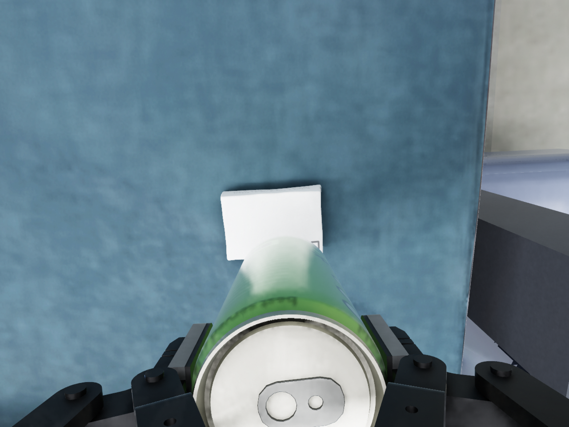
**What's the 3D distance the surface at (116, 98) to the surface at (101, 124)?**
~2.3 cm.

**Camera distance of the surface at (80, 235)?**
~30.7 cm.

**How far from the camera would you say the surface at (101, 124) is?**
~29.0 cm.

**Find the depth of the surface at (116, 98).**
~28.7 cm.

